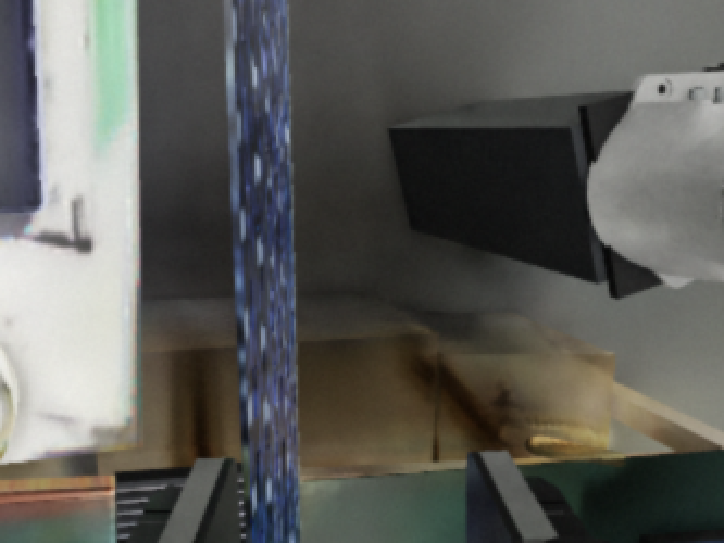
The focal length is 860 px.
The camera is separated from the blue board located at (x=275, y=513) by 22.6 cm.
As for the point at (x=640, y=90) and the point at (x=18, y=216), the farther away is the point at (x=640, y=90).
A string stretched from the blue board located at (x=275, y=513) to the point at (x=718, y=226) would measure 49.3 cm.
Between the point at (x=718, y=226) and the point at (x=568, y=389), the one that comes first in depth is the point at (x=718, y=226).
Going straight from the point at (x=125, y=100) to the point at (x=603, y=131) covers 46.3 cm.
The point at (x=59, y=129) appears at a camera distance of 37.8 cm.
